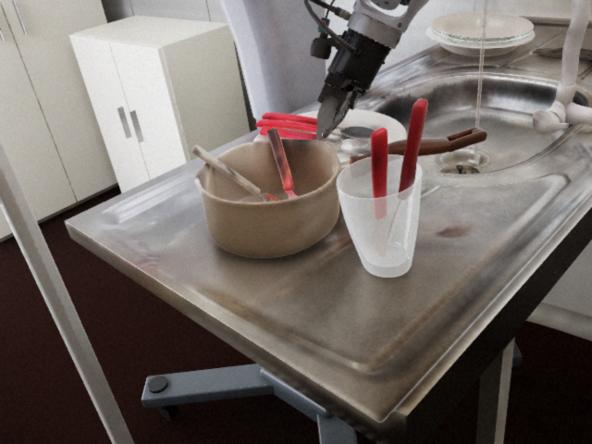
In the real scene, the red handled fork at pixel (277, 145) and the red handled utensil at pixel (417, 114) are separated by 0.280m, point to point.
The scene depth at the red handled utensil at pixel (417, 114) is 0.475m.
Between the spot at (133, 112) and the red handled fork at pixel (277, 145), the more distant from the lens is the spot at (133, 112).
Of the two, the white tap at pixel (568, 112) and the red handled knife at pixel (376, 146), the one nearest the camera is the red handled knife.
Of the spot at (194, 47) and the spot at (535, 212), the one farther from the camera is the spot at (194, 47).
From the lens, the spot at (218, 149) is about 0.900m away.
The estimated distance from the white tap at pixel (568, 112) to the red handled knife at pixel (376, 146) is 0.483m.
